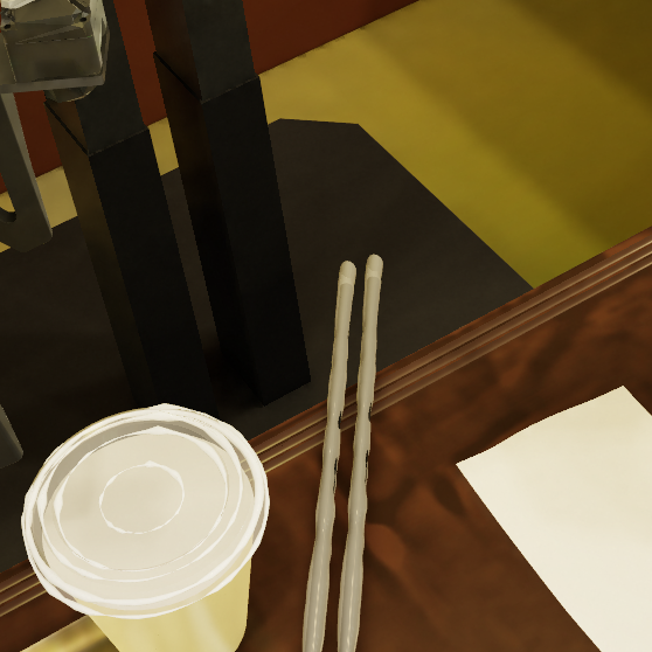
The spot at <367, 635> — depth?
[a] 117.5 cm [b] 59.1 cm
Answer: [b]
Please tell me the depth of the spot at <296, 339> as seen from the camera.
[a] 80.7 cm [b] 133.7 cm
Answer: [b]
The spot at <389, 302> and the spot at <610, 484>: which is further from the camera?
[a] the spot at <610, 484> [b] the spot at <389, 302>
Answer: [b]
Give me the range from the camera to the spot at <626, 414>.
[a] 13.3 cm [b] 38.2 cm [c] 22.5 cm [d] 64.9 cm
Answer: [d]
